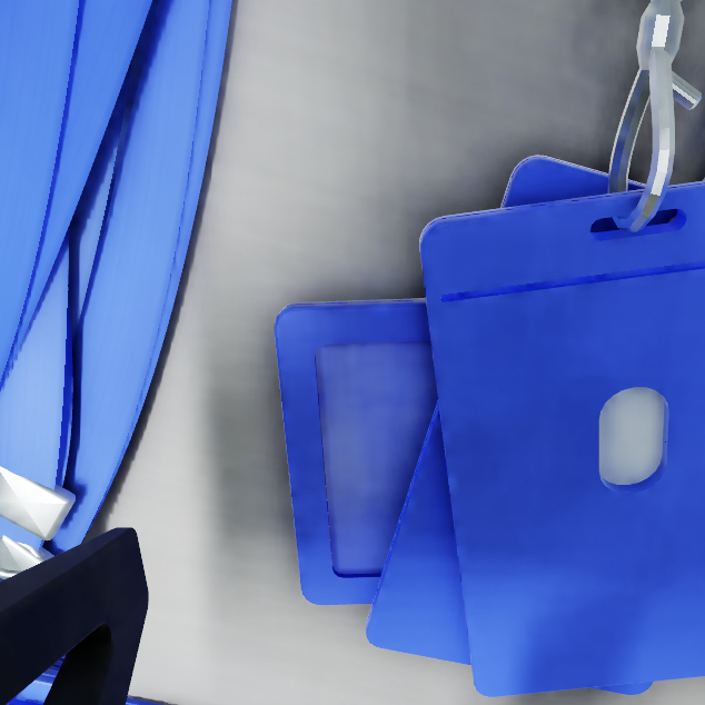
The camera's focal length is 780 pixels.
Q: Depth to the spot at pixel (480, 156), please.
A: Roughly 144mm
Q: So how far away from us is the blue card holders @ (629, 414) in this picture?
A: Roughly 139mm
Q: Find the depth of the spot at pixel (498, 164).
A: Roughly 144mm
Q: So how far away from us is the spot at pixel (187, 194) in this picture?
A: Roughly 146mm
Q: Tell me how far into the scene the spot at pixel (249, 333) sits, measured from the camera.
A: Roughly 157mm
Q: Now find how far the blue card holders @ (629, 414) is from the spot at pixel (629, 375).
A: Roughly 10mm
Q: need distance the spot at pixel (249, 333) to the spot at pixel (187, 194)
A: Roughly 29mm
